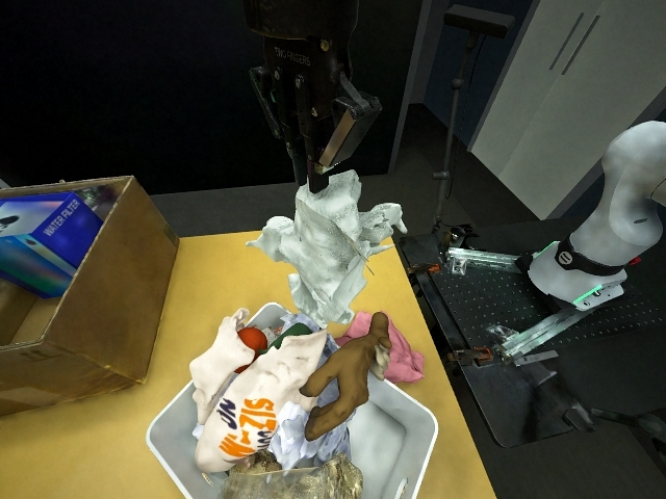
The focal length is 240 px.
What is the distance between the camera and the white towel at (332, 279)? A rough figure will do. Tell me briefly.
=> 32 cm or so.
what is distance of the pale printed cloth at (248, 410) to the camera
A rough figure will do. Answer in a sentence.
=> The camera is 39 cm from the pale printed cloth at (248, 410).
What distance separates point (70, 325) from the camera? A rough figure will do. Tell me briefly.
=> Roughly 42 cm.
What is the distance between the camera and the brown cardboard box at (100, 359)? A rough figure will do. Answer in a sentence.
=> It's roughly 46 cm from the lens.
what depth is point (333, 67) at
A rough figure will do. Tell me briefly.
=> Around 16 cm.
